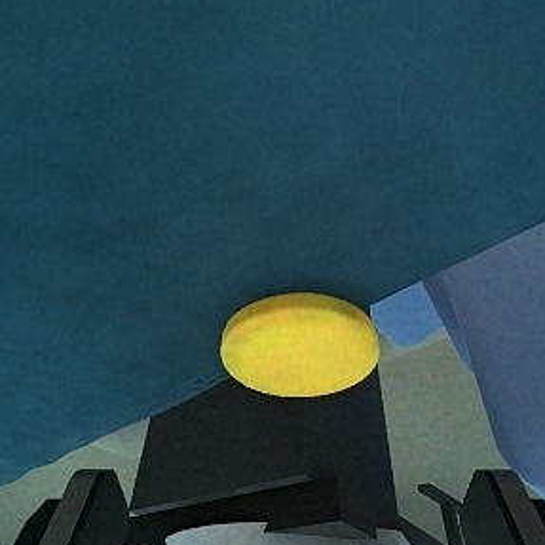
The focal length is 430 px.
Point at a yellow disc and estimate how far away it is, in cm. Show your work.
Location: (300, 363)
Endpoints: (222, 344), (379, 344)
Size in pixels = 379 - 222 = 157 px
Real size ≈ 4.6 cm
Depth = focal length * real size / size in pixels = 430 * 4.6 / 157 = 12.6 cm
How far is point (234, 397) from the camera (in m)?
0.300
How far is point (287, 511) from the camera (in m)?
0.240
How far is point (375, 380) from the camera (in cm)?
39.7
